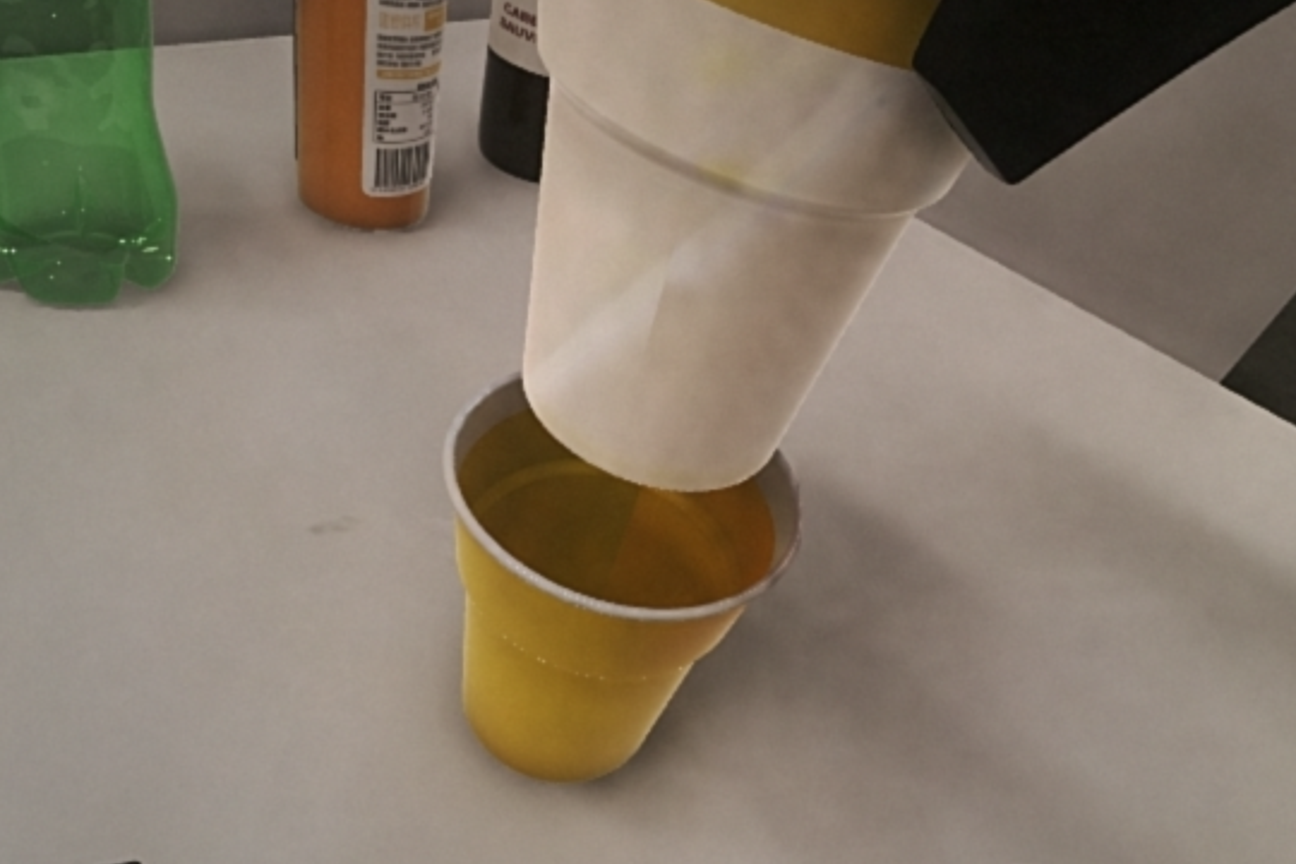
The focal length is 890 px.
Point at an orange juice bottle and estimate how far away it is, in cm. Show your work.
Location: (366, 20)
Edge pixels: (293, 79), (438, 79)
Size in pixels = 438 - 293 = 145 px
Actual size ≈ 5.3 cm
Depth = focal length · actual size / size in pixels = 890 · 5.3 / 145 = 32.5 cm
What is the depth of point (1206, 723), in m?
0.287
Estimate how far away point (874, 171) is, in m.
0.102
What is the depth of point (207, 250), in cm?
32.6
